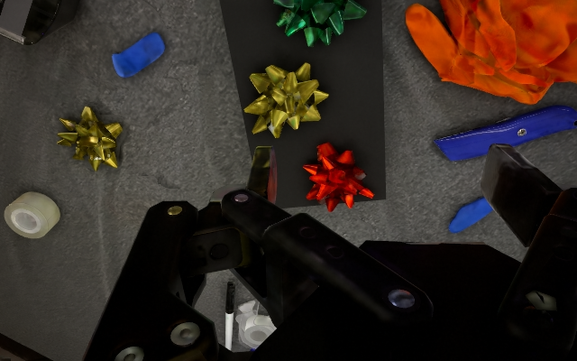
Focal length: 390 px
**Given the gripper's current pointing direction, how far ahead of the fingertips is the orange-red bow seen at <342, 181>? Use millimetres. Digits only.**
172

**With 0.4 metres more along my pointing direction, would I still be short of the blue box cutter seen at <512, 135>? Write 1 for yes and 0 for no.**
0

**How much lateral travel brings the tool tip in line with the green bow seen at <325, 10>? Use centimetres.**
1.5 to the left

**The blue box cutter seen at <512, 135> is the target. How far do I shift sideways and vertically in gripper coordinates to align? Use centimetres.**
18.7 to the right, 8.3 down

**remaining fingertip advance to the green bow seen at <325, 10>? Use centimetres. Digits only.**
16.4

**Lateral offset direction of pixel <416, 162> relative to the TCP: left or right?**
right

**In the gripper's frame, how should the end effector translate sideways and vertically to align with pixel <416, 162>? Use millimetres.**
99 to the right, 124 down

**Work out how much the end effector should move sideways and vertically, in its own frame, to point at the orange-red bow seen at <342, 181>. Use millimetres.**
8 to the right, 109 down

